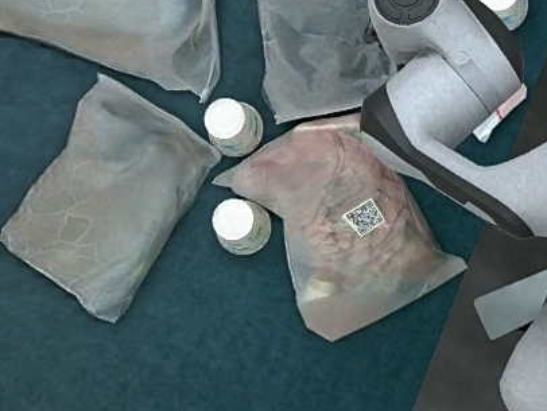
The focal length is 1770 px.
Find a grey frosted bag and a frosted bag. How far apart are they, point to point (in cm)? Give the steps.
Grey frosted bag: at (130, 158), depth ≈ 229.6 cm
Frosted bag: at (306, 174), depth ≈ 226.2 cm
Difference across the image ≈ 23.1 cm
Depth difference = 229.6 - 226.2 = 3.4 cm
Distance = √(difference across the image² + depth difference²) = √(23.1² + 3.4²) = 23.3 cm
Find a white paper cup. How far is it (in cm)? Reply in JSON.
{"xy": [224, 121], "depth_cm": 225.2}
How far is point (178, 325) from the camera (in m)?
2.301
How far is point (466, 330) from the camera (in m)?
2.975
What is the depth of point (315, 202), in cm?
226.1
